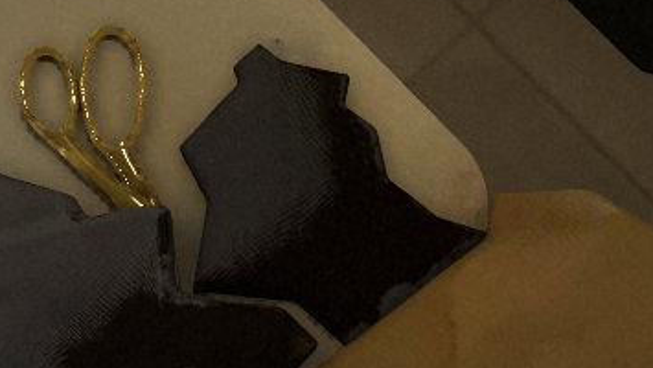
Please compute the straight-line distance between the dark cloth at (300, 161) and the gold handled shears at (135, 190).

7.8 cm.

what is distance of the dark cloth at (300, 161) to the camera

73.0 cm.

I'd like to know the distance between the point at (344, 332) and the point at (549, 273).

9.6 cm.

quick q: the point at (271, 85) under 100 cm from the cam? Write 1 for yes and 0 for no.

1

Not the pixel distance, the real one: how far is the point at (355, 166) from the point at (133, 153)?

10.4 cm.

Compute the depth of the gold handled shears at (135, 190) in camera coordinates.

72.4 cm.

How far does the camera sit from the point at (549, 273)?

71.3 cm.

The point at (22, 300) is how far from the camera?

70.3 cm.

